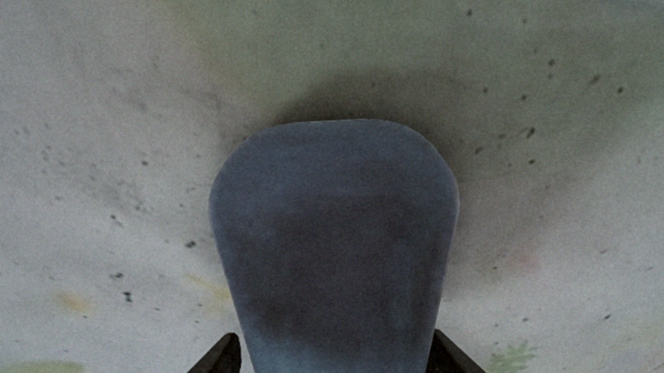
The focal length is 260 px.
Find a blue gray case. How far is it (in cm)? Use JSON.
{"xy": [299, 234], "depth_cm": 5.3}
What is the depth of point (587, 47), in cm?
6.7
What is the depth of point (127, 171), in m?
0.083
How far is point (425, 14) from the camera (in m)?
0.064
